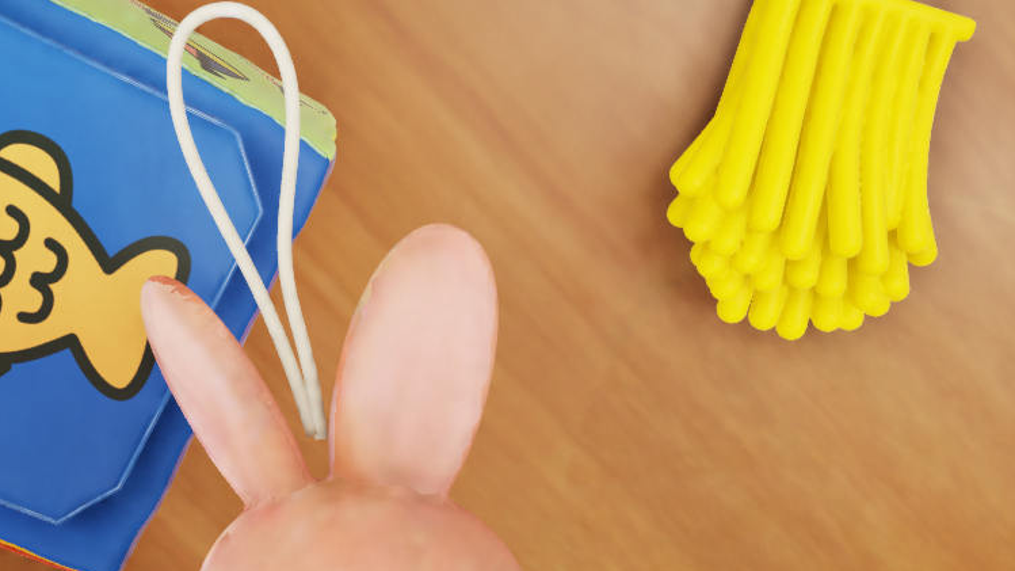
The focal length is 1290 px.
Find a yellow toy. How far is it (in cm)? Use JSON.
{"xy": [775, 191], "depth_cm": 23.6}
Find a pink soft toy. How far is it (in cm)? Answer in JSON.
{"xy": [313, 558], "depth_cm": 11.8}
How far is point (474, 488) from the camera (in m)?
0.277
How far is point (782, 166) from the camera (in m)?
0.236
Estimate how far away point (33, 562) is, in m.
0.280
